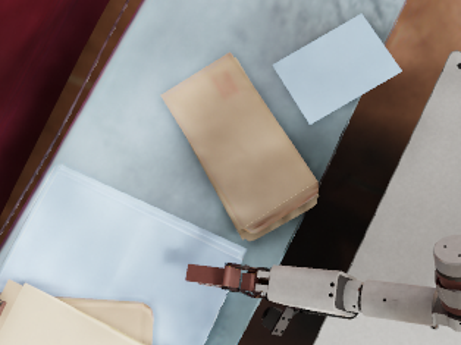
Length of the paper sheet seen at 364,60, in centimeters?
=> 15.0 centimetres
open gripper how much for the paper sheet seen at 364,60, in centimeters?
=> 10.3 centimetres
I'd like the distance from the camera to the large paper sheet seen at 59,238. (Unit: centimeters)
=> 104.9 centimetres
